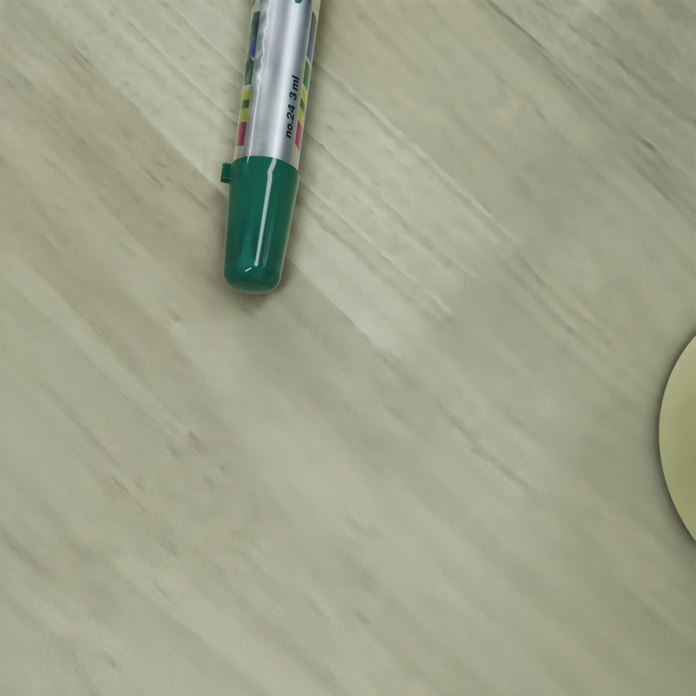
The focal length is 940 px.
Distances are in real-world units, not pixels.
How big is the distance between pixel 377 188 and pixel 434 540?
9.7 cm

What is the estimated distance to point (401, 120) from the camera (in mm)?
268

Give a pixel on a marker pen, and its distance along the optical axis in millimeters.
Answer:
(271, 122), 244 millimeters

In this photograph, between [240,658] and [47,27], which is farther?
[47,27]

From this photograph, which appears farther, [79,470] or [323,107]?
[323,107]

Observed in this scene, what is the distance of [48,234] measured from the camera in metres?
0.250

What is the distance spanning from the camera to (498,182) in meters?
0.265

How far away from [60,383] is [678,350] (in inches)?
6.49

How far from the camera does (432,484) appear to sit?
0.788 ft

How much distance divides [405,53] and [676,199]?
89 millimetres

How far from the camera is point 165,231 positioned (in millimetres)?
253

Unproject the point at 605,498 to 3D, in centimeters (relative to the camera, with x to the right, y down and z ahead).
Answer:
(6.7, 3.9, 24.3)

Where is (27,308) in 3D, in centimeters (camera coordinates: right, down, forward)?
(-8.4, -1.0, 24.4)

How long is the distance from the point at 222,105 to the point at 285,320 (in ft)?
0.216

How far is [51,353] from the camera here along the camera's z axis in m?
0.242

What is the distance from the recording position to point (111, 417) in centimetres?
23.8

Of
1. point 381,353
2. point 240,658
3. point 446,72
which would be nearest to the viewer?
point 240,658

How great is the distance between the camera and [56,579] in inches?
8.93
